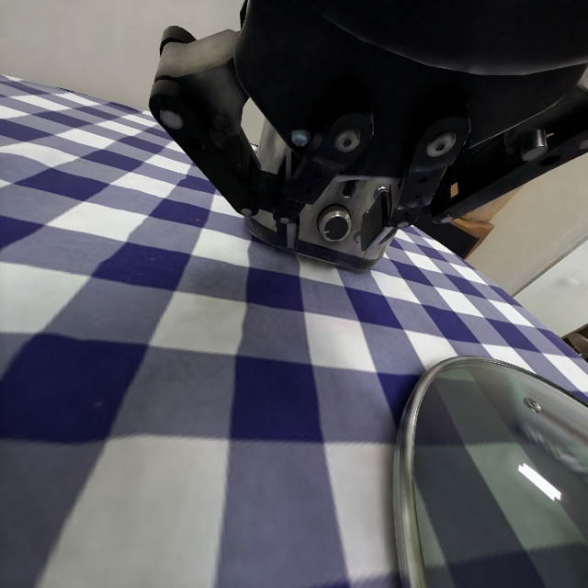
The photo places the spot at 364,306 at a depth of one hundred ninety-two millimetres.
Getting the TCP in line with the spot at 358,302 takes thirty-two millimetres to the right and forty-one millimetres down.
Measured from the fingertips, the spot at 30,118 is three hundred sixty-four millimetres away.
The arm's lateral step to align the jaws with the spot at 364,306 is thirty-six millimetres to the right.
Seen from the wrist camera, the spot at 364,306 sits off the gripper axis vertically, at forty-five millimetres down.
